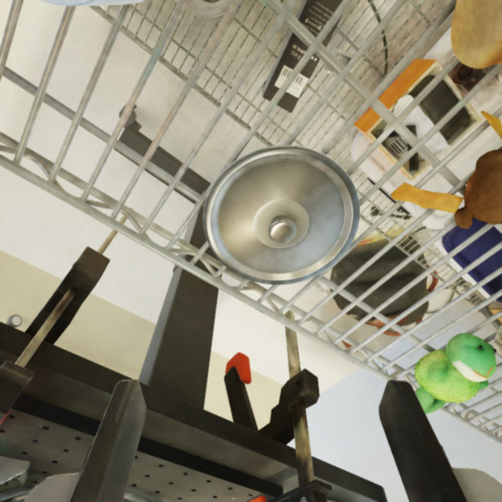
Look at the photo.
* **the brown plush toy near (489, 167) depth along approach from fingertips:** 0.090m
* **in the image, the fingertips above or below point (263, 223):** below
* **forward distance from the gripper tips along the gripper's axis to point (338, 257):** 0.097m
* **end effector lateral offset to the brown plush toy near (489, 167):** right 0.126m
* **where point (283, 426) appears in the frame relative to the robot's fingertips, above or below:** below
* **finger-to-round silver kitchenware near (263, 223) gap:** 0.097m
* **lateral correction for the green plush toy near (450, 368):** right 0.155m
